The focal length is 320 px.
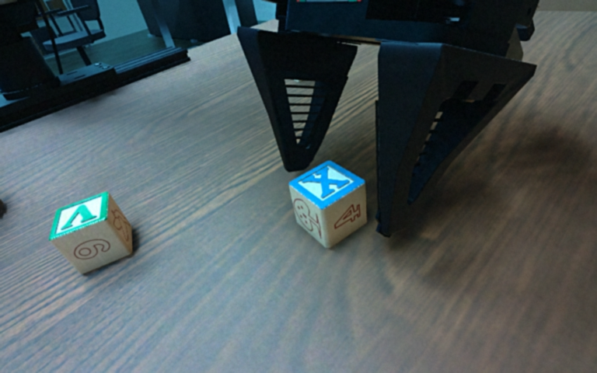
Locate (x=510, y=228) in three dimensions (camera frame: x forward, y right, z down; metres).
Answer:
(0.162, 0.108, 0.021)

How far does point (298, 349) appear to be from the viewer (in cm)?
13.1

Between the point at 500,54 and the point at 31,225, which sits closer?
the point at 500,54

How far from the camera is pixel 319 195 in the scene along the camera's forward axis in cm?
16.0

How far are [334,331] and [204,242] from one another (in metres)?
0.094

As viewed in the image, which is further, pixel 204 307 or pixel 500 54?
pixel 204 307

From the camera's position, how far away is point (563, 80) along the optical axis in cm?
27.7

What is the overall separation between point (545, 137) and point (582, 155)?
25mm

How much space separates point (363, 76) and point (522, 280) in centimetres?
27.3

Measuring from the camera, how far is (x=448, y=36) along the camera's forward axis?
0.275 feet

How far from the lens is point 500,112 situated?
25.2cm

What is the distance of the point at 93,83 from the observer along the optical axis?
44.6 centimetres

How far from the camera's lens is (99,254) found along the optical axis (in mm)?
179

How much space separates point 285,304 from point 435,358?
6.5 centimetres

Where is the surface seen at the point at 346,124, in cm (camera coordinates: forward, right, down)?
(27.5, 4.1, -5.3)

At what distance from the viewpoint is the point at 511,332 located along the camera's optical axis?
0.406 feet

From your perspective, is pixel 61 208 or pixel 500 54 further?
pixel 61 208
